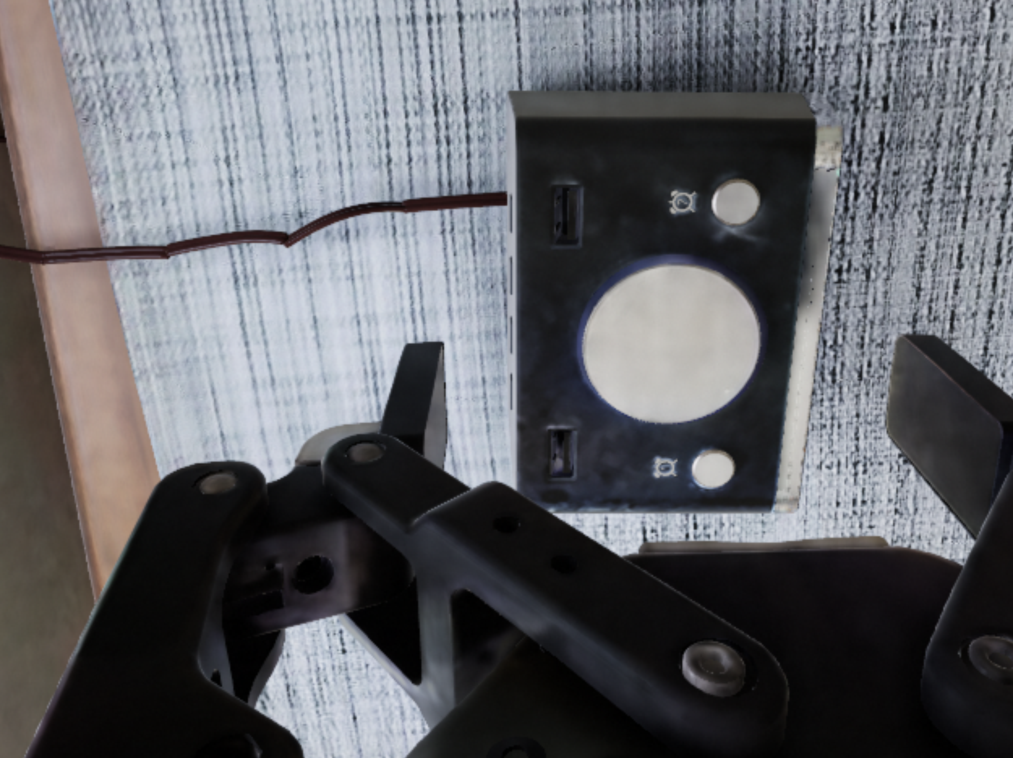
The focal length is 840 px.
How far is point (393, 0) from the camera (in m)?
0.229
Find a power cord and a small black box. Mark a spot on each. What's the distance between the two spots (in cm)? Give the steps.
Power cord: pixel (57, 258), depth ≈ 24.8 cm
Small black box: pixel (618, 203), depth ≈ 17.9 cm
Gap in the image plane ≈ 15.8 cm
Depth gap = 24.8 - 17.9 = 6.9 cm
Distance = √(gap in the image plane² + depth gap²) = √(15.8² + 6.9²) = 17.2 cm
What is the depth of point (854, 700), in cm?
7.7
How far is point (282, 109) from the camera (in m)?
0.237
